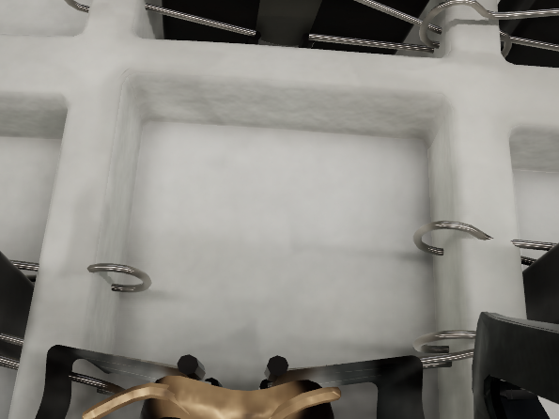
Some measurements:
What is the distance between the spot at pixel (20, 147) and the spot at pixel (21, 403), measured point to point?
(A) 8.5 centimeters (B) 2.1 centimeters (C) 4.2 centimeters
A
For the spot at pixel (194, 184) and the spot at pixel (482, 232), whose distance to the camera is larger?
(A) the spot at pixel (482, 232) (B) the spot at pixel (194, 184)
B
Distance from camera to the spot at pixel (411, 100): does it exceed 40 centimeters?
(A) No (B) Yes
A
Tell me how far into the scene the spot at pixel (21, 403) sits, measured from the camera.
(A) 54.8 centimeters (B) 13.5 centimeters (C) 27.2 centimeters (D) 110.6 centimeters
B
